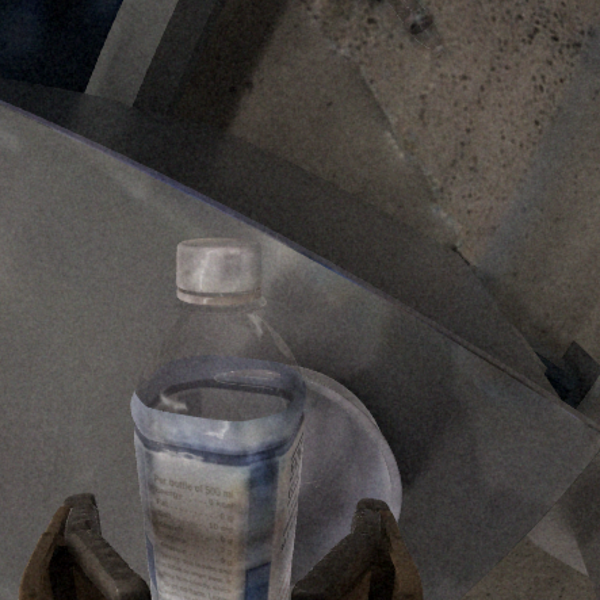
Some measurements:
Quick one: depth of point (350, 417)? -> 27.2 centimetres.
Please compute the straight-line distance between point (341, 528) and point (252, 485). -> 12.2 centimetres.
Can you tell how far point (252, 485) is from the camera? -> 16.3 centimetres.
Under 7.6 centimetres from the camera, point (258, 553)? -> No.
